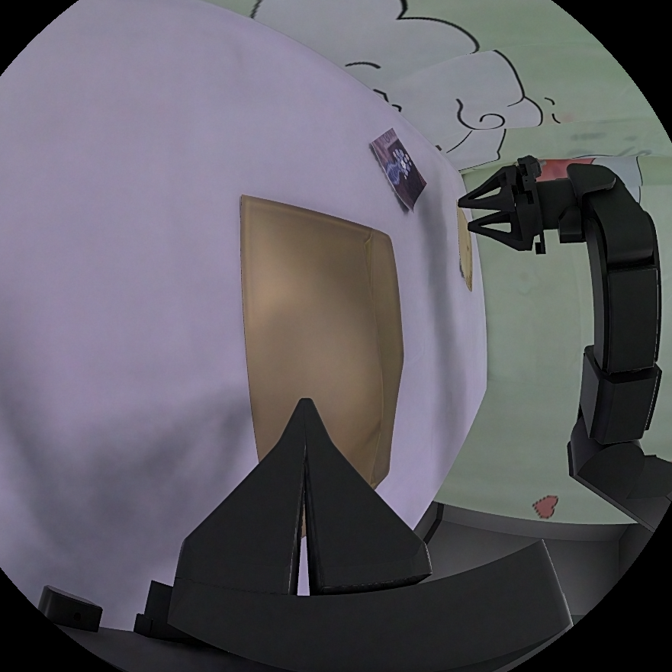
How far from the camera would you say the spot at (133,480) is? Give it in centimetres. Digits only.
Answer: 8.1
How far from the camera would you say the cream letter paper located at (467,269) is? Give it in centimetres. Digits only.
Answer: 49.9
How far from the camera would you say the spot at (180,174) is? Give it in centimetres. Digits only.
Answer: 9.5
